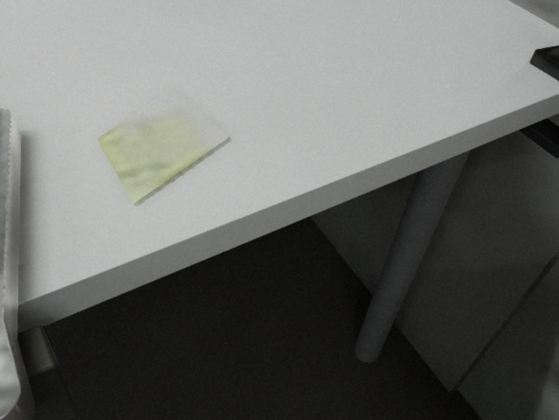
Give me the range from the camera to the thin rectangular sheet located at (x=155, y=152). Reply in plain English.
In this image, the depth of the thin rectangular sheet located at (x=155, y=152) is roughly 0.350 meters.
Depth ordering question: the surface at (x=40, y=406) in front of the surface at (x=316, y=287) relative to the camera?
Yes.
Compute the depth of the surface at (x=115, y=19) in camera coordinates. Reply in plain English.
The camera is separated from the surface at (x=115, y=19) by 0.478 meters.
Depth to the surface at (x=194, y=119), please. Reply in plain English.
From where the picture was taken, the surface at (x=194, y=119) is about 0.378 meters away.
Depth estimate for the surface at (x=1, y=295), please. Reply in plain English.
The distance from the camera to the surface at (x=1, y=295) is 0.246 meters.
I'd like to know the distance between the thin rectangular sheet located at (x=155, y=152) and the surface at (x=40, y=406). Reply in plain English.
The actual distance between the thin rectangular sheet located at (x=155, y=152) and the surface at (x=40, y=406) is close to 0.172 meters.
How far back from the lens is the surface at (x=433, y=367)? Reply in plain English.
The camera depth at the surface at (x=433, y=367) is 0.950 meters.
